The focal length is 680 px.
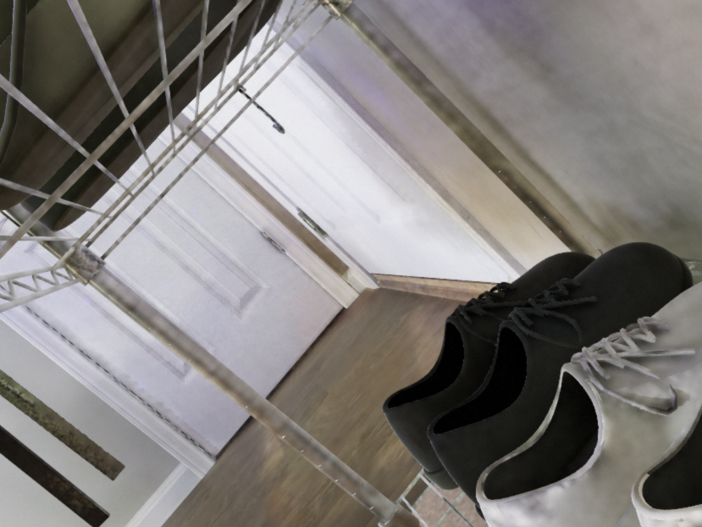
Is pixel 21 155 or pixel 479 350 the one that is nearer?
pixel 21 155

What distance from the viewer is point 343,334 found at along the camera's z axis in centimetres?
200.3

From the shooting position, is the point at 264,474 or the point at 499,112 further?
the point at 264,474

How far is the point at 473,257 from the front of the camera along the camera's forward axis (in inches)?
48.79

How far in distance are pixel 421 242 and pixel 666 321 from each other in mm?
903

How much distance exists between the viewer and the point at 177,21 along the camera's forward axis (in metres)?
0.319

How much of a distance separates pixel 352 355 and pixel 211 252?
58.5 centimetres

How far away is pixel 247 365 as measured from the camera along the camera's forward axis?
83.19 inches

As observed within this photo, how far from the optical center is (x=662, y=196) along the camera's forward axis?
65.4 cm

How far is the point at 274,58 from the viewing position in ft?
3.692

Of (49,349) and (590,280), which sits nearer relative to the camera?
(590,280)

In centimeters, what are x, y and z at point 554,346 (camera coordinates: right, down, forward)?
(17.1, 6.9, 57.4)

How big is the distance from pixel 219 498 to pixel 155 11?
1708mm

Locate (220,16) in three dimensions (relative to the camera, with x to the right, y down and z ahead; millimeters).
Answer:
(-83, -157, 436)

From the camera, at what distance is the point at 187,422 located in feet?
6.784

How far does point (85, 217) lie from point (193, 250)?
12.61 inches

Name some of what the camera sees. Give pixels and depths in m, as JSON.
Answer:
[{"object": "wire rack", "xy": [341, 475], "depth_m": 0.725}]

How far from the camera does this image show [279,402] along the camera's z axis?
2.008m
